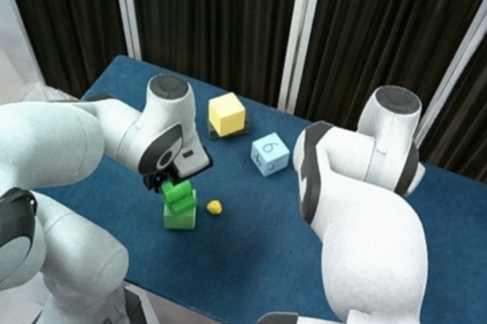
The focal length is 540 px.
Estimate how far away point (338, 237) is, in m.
0.543
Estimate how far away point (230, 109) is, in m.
1.387
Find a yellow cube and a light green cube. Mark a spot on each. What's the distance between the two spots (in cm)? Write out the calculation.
Yellow cube: pixel (222, 108), depth ≈ 138.7 cm
Light green cube: pixel (182, 222), depth ≈ 128.7 cm
Offset across the image ≈ 29.0 cm
Depth offset = 138.7 - 128.7 = 10.0 cm
Distance = sqrt(offset across the image^2 + depth offset^2) = sqrt(29.0^2 + 10.0^2) = 30.7 cm
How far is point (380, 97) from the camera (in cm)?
82.1
